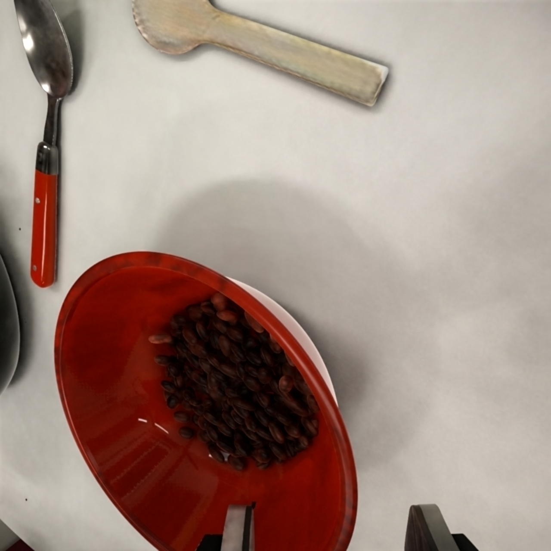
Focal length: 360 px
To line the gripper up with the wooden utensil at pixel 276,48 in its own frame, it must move 14.3 centimetres up.
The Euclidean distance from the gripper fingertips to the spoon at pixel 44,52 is 27.2 centimetres.
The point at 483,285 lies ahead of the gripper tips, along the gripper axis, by 5.3 centimetres.
